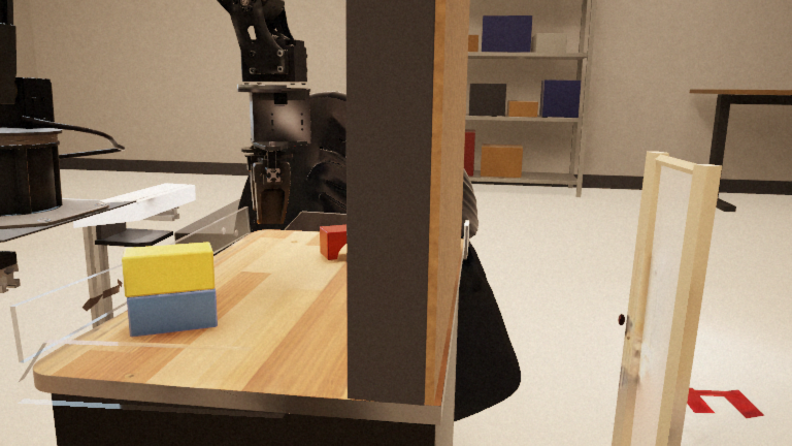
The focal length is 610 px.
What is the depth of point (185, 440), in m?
0.369
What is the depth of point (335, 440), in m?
0.355
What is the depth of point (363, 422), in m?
0.350
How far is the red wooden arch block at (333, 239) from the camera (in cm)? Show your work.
True span ~ 3.5 cm
Edges: (333, 226), (333, 259)
Span in the image = 259 - 226 = 33 px
Distance = focal length * true span / span in the image = 610 * 3.5 / 33 = 64.7 cm
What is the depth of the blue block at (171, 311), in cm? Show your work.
True span ~ 2.9 cm
Edges: (170, 293), (174, 332)
Span in the image = sqrt((174 - 170)**2 + (332 - 293)**2) = 39 px
Distance = focal length * true span / span in the image = 610 * 2.9 / 39 = 45.4 cm
